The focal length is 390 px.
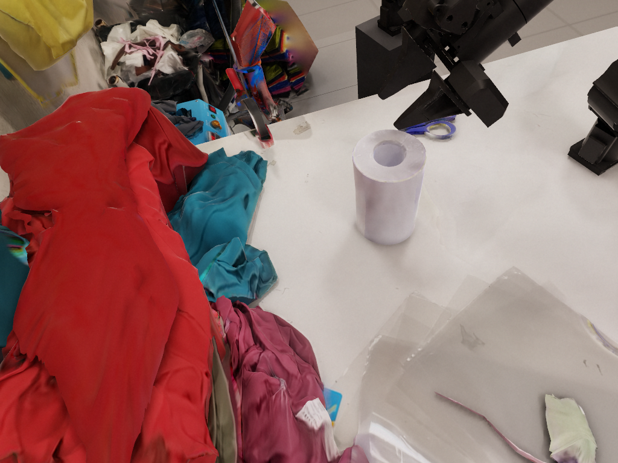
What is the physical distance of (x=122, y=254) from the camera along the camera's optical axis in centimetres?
41.6

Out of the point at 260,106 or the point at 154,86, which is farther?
the point at 154,86

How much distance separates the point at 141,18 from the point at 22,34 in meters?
0.889

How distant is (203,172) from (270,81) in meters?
1.591

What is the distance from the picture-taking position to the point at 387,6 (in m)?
0.872

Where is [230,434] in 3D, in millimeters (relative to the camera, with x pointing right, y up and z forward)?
(-83, -218, 414)

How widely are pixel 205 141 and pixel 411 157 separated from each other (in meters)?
0.836

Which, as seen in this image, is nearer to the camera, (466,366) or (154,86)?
(466,366)

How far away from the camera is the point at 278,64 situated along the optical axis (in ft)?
6.730

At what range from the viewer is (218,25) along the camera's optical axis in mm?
1822

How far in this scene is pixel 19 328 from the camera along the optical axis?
39.0 centimetres

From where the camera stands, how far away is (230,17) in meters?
1.850

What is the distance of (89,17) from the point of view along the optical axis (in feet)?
3.041

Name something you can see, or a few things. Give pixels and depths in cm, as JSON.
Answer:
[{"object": "large white label roll", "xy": [392, 189], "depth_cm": 47.5}, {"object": "red garment", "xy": [96, 313], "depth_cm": 38.1}]

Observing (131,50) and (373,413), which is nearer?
(373,413)

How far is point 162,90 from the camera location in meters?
1.472

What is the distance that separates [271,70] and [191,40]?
1.868 feet

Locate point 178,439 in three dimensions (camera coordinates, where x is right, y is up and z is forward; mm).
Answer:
(-121, -193, 360)
